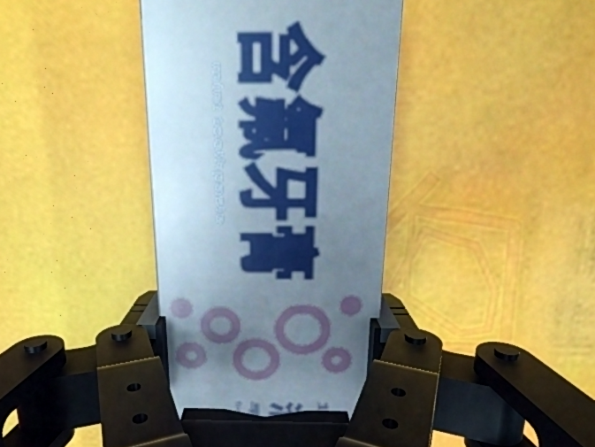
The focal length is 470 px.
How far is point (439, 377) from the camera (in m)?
0.105
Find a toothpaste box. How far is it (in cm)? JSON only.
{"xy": [301, 242], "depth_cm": 11.9}
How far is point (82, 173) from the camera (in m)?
0.162
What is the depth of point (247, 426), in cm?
8.3
